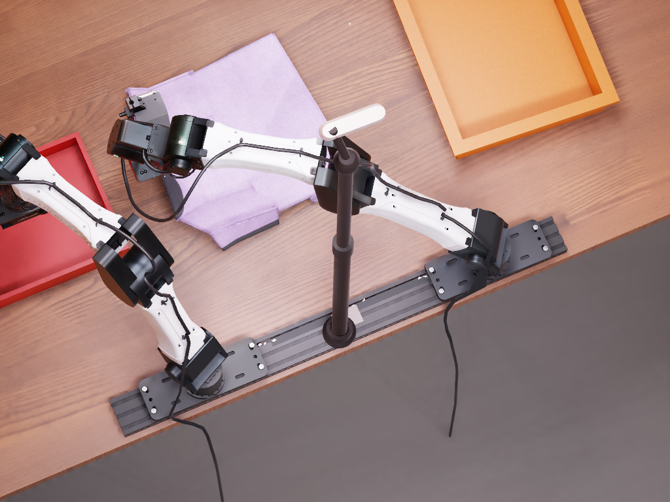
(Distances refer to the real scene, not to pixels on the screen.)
Euclidean the spot at (249, 471)–the spot at (653, 458):
76 centimeters
the spot at (142, 197) z distance from camera:
446 centimeters
the spot at (546, 331) observed depth:
517 centimeters
the spot at (133, 185) observed depth:
446 centimeters
the spot at (466, 444) observed depth:
510 centimeters
the spot at (467, 476) depth from viewpoint:
509 centimeters
the spot at (249, 471) observed depth:
508 centimeters
camera depth of the spot at (653, 458):
510 centimeters
